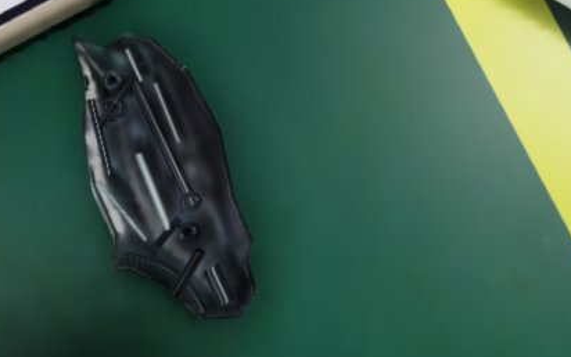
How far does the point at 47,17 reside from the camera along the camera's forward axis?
0.18 meters

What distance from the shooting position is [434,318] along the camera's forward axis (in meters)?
0.17

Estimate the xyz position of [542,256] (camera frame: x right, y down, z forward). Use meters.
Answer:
(0.063, 0.019, 0.170)

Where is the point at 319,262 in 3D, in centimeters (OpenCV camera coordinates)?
(0.9, 2.1, 17.7)

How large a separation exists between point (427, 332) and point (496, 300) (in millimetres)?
19

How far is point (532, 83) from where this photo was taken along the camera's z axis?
0.17 meters

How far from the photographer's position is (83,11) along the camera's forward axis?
0.610 ft

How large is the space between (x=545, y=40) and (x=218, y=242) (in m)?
0.09

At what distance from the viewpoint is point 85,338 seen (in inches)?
7.31

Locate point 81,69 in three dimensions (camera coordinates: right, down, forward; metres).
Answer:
(-0.050, -0.027, 0.181)

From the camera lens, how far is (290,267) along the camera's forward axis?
17.8 centimetres

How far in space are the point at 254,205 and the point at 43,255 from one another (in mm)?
56

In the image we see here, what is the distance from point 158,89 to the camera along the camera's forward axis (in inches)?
6.79

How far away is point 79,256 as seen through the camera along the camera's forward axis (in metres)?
0.19

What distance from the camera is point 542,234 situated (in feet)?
0.56

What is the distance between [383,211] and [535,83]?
4.8 centimetres

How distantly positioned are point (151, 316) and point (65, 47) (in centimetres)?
7.1
